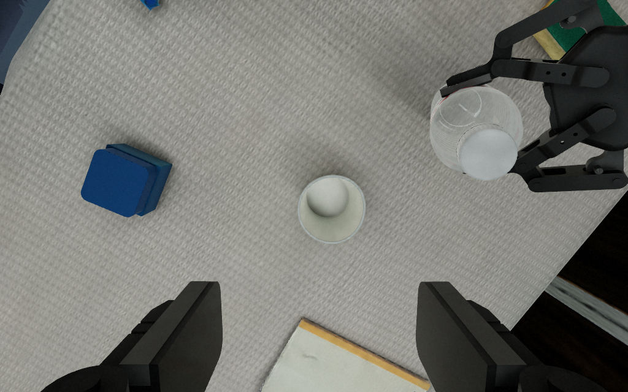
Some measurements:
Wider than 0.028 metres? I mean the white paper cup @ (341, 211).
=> yes
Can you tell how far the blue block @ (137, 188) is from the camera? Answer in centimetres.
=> 37.5
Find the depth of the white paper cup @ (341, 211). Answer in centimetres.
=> 43.8
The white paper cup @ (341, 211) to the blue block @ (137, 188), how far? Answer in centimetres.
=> 23.1
